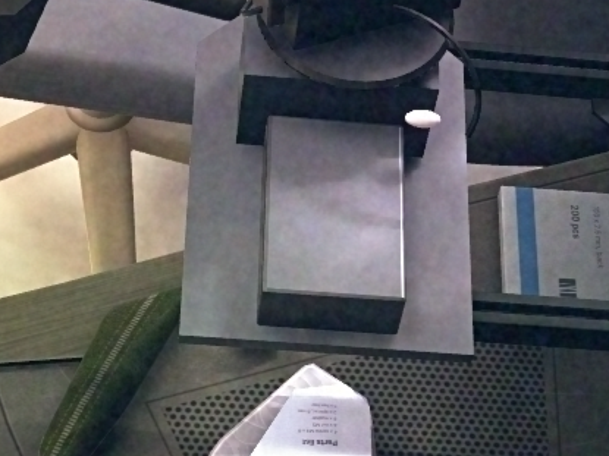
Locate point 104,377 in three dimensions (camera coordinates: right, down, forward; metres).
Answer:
(-0.120, 0.090, 1.224)

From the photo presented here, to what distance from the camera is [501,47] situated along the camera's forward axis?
3.830ft

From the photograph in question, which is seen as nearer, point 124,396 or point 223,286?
point 223,286

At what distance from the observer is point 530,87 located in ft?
3.838

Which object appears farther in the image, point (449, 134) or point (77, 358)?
point (77, 358)

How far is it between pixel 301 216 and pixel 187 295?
0.071 m

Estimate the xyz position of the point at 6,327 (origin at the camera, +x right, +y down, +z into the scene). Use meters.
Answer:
(-0.186, 0.062, 1.268)

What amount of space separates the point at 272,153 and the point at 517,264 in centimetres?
31.6

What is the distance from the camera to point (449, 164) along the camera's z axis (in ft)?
3.624

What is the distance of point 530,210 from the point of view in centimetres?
135.2

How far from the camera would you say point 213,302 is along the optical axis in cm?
103.8

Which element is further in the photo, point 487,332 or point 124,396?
point 124,396

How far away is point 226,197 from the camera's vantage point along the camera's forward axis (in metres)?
1.077

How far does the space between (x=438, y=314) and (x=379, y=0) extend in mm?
164

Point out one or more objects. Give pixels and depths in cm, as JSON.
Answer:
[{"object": "marbled packet", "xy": [319, 433], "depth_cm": 122.3}, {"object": "dark green pouch", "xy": [129, 342], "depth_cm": 124.1}]

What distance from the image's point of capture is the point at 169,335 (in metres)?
1.261

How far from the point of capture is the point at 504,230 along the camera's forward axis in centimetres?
134.0

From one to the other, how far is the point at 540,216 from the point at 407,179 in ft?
0.901
